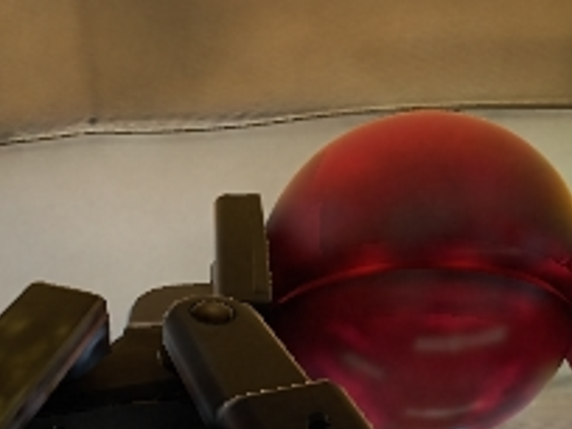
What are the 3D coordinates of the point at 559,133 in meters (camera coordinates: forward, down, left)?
(0.276, -0.021, -0.073)

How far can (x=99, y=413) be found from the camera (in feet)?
0.375

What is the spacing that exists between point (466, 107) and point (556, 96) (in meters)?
0.024

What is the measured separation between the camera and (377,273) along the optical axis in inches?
5.54

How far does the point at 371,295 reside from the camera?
0.140 m

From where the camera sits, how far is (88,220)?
0.248 meters

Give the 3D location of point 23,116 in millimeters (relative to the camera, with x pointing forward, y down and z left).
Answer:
(257, -24, 66)

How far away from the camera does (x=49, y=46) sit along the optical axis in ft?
0.793

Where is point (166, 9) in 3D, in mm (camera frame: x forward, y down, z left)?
(237, -47, 27)

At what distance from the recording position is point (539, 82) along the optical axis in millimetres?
274

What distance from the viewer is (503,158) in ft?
0.487

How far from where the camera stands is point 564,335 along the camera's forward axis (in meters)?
0.147

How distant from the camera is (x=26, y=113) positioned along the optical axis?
0.257 m

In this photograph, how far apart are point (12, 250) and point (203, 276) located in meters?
0.046
